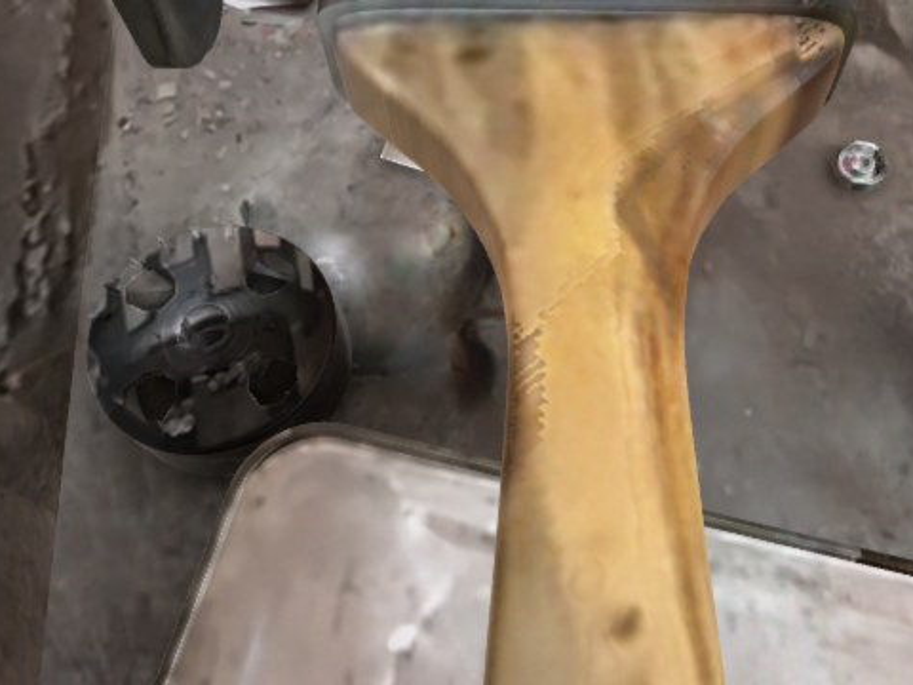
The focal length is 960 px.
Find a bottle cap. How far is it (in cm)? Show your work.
Pixel: (860, 160)
Endpoints: (837, 154), (884, 177)
Size in the image = √((884 - 837)² + (177 - 154)²) = 52 px
Real size ≈ 2.8 cm
Depth = focal length × real size / size in the image = 960 × 2.8 / 52 = 51.7 cm
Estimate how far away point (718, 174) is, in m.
0.106
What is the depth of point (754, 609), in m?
0.191
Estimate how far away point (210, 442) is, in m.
0.434
